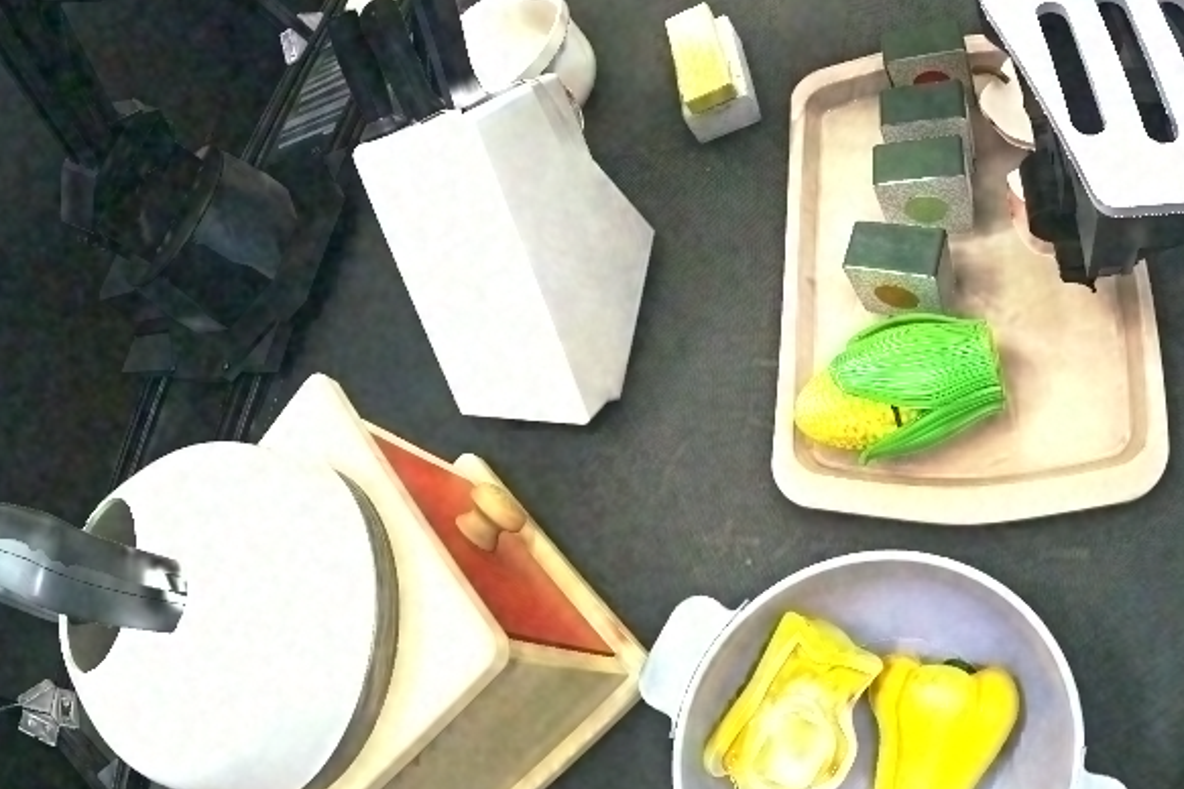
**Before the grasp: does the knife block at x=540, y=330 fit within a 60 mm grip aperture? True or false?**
False.

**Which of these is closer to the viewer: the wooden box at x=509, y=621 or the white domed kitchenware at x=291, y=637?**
The white domed kitchenware.

